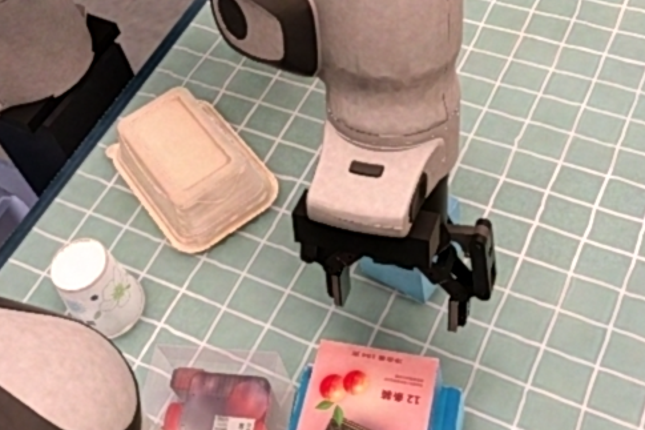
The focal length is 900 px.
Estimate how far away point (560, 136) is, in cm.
92.7
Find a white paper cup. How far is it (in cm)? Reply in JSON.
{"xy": [80, 274], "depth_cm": 80.5}
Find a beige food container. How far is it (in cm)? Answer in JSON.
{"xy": [194, 189], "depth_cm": 87.4}
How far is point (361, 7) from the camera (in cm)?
50.0
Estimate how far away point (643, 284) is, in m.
0.813
